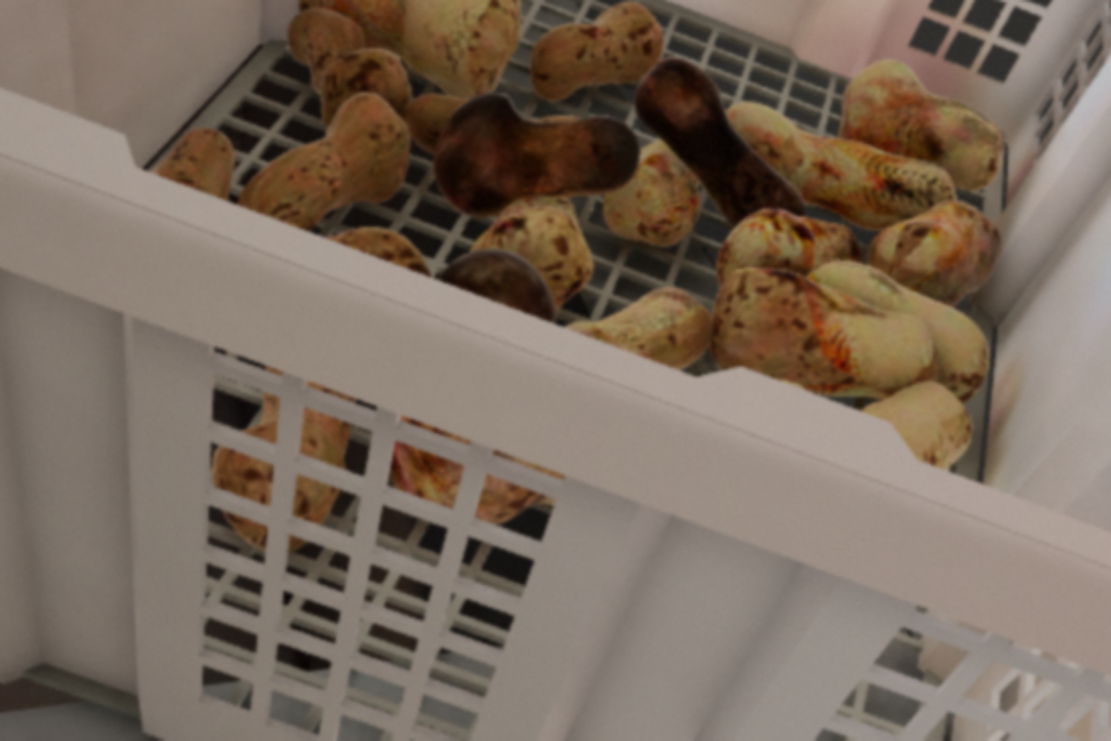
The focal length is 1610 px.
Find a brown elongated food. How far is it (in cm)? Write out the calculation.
Location: (547, 162)
Edges: (437, 144), (626, 185)
Apparent size = sqrt((626 - 437)^2 + (185 - 144)^2) = 193 px
Real size: about 6.0 cm
Distance from the camera = focal length * real size / apparent size = 1610 * 6.0 / 193 = 50.1 cm
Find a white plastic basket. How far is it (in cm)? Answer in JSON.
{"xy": [640, 612], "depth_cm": 29.7}
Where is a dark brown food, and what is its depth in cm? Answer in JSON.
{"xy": [689, 108], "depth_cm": 52.7}
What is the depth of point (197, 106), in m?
0.533
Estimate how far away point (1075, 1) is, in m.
0.654
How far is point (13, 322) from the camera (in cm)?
28.4
